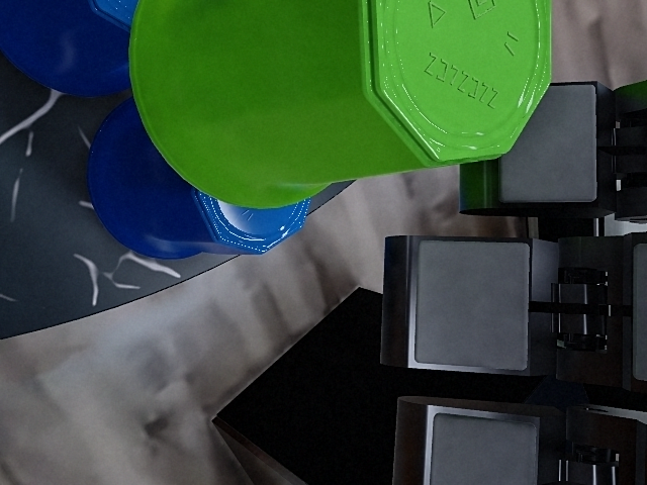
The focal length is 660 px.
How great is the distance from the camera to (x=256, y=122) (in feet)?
0.45

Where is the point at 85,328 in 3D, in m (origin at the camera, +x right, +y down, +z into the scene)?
(-0.357, 0.130, 0.992)

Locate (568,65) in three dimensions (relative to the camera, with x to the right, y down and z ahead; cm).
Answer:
(58.5, -42.3, 157.7)

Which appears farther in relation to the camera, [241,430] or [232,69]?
[241,430]

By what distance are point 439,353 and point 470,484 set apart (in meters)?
0.03

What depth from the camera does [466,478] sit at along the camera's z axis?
130 mm

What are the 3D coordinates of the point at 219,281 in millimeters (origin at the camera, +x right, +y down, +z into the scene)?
(-174, 66, 1113)

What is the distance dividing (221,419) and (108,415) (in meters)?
0.19

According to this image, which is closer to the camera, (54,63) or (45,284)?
(54,63)

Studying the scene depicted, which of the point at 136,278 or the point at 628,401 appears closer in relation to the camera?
the point at 136,278

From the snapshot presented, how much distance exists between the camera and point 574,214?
6.30 inches

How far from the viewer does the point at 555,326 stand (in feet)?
0.47

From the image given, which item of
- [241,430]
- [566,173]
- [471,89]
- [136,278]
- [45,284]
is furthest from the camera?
[241,430]

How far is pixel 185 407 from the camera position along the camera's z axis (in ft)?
3.63

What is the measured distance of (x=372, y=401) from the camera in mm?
986

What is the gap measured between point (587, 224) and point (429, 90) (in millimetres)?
1387

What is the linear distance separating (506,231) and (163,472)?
90.9 cm

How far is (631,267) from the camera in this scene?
13.0 centimetres

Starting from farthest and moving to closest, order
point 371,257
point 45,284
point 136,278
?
point 371,257 > point 136,278 > point 45,284

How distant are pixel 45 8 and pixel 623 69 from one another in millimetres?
1769

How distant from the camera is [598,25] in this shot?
1625 millimetres

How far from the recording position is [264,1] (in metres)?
0.12
